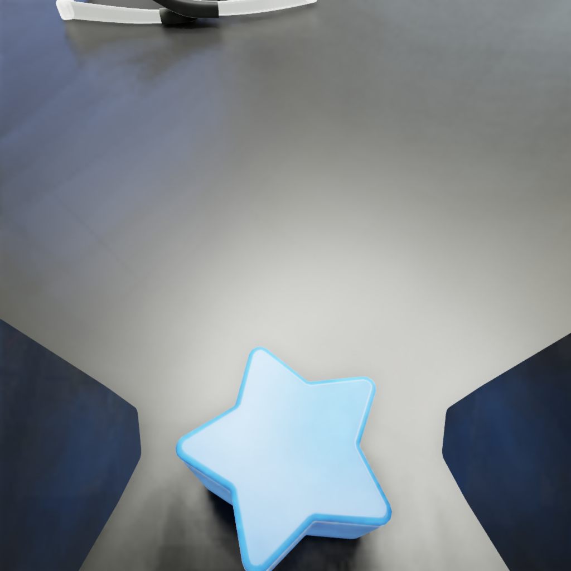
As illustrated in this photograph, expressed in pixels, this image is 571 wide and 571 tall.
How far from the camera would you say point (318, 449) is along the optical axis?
3.49 inches

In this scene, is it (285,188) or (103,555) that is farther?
(285,188)

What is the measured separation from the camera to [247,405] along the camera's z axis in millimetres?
93

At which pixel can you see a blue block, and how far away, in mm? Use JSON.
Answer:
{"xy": [300, 446], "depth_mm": 89}

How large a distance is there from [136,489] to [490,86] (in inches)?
8.95

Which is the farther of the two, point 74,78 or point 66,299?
point 74,78

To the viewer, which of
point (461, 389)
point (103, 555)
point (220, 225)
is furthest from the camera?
point (220, 225)

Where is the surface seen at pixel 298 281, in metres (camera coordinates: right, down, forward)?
(0.004, -0.001, 0.158)

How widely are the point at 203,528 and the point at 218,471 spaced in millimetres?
41

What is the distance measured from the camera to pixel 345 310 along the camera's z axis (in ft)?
0.497

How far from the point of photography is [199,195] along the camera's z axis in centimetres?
17.9

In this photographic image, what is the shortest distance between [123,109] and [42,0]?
0.118 metres

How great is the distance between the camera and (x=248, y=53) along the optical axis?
0.764ft

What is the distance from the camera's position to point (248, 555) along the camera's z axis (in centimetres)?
7.9

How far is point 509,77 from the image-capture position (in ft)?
0.730

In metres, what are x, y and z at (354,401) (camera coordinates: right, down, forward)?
(0.014, 0.024, 0.094)

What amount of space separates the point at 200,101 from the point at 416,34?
0.125m

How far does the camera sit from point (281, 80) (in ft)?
0.723
